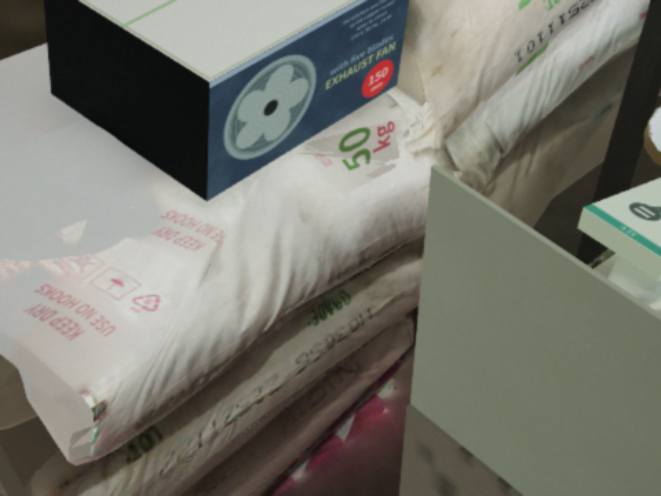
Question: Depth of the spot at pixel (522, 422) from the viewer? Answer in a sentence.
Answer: Looking through the camera, the spot at pixel (522, 422) is about 112.0 cm away.

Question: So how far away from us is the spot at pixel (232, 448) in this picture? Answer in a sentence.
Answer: The z-distance from the camera to the spot at pixel (232, 448) is 197.9 cm.

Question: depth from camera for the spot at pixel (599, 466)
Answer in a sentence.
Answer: Looking through the camera, the spot at pixel (599, 466) is about 106.6 cm away.

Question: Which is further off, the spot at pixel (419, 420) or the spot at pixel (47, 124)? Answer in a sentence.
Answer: When the spot at pixel (419, 420) and the spot at pixel (47, 124) are compared by camera distance, the farther is the spot at pixel (47, 124).

